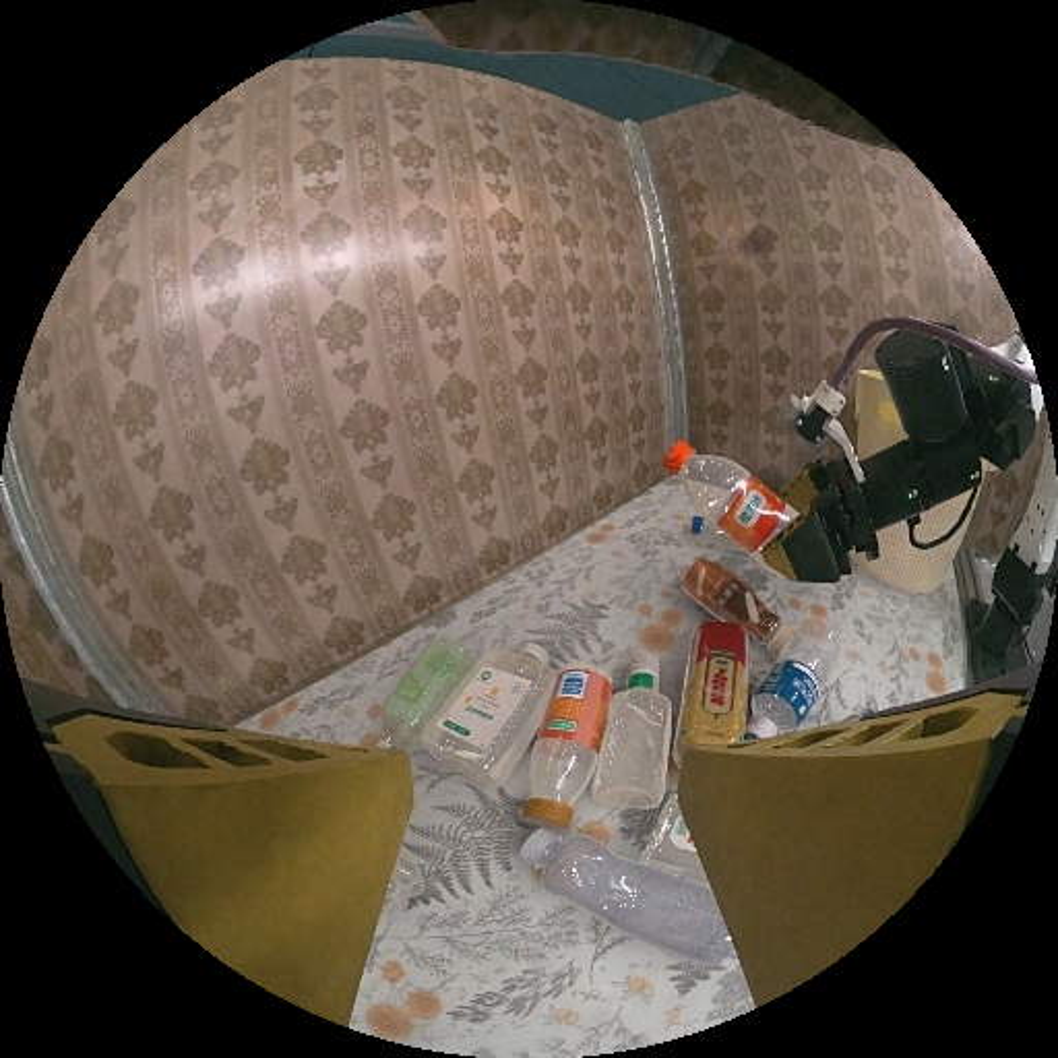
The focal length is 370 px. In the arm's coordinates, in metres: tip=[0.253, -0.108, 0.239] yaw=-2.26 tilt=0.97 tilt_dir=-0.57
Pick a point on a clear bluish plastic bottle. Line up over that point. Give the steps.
Clear bluish plastic bottle: pixel (639, 916)
Spot straight below the gripper: (586, 884)
Offset right in the image ~ 0.033 m
Offset up in the image ~ -0.031 m
Image right, in the arm's axes = (cos(yaw), sin(yaw)) = (cos(-2.26), sin(-2.26)) = (-0.636, -0.772)
Image up, in the arm's axes = (-sin(yaw), cos(yaw)) = (0.772, -0.636)
Move = offset right * image right + offset up * image up = 0.033 * (-0.636, -0.772) + (-0.031) * (0.772, -0.636) = (-0.045, -0.006) m
Target = tip + move = (0.253, -0.108) + (-0.045, -0.006) = (0.208, -0.114) m
Length of the move = sqrt((-0.045)**2 + (-0.006)**2) = 0.045 m
Already lined up (within 0.02 m)? 0.045 >= 0.02, so no
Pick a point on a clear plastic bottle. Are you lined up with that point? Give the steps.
Clear plastic bottle: pixel (734, 505)
Spot straight below the gripper: (586, 884)
Offset right in the image ~ 0.153 m
Offset up in the image ~ 0.212 m
Image right, in the arm's axes = (cos(yaw), sin(yaw)) = (cos(-2.26), sin(-2.26)) = (-0.636, -0.772)
Image up, in the arm's axes = (-sin(yaw), cos(yaw)) = (0.772, -0.636)
Move = offset right * image right + offset up * image up = 0.153 * (-0.636, -0.772) + 0.212 * (0.772, -0.636) = (0.066, -0.253) m
Target = tip + move = (0.253, -0.108) + (0.066, -0.253) = (0.319, -0.361) m
Length of the move = sqrt(0.066**2 + (-0.253)**2) = 0.261 m
Lined up (within 0.02 m)? 0.261 >= 0.02, so no
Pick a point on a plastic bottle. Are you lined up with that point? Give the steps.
Plastic bottle: pixel (720, 645)
Spot straight below the gripper: (586, 884)
Offset right in the image ~ 0.151 m
Offset up in the image ~ 0.191 m
Image right, in the arm's axes = (cos(yaw), sin(yaw)) = (cos(-2.26), sin(-2.26)) = (-0.636, -0.772)
Image up, in the arm's axes = (-sin(yaw), cos(yaw)) = (0.772, -0.636)
Move = offset right * image right + offset up * image up = 0.151 * (-0.636, -0.772) + 0.191 * (0.772, -0.636) = (0.051, -0.238) m
Target = tip + move = (0.253, -0.108) + (0.051, -0.238) = (0.304, -0.346) m
Length of the move = sqrt(0.051**2 + (-0.238)**2) = 0.243 m
Lined up (within 0.02 m)? 0.243 >= 0.02, so no
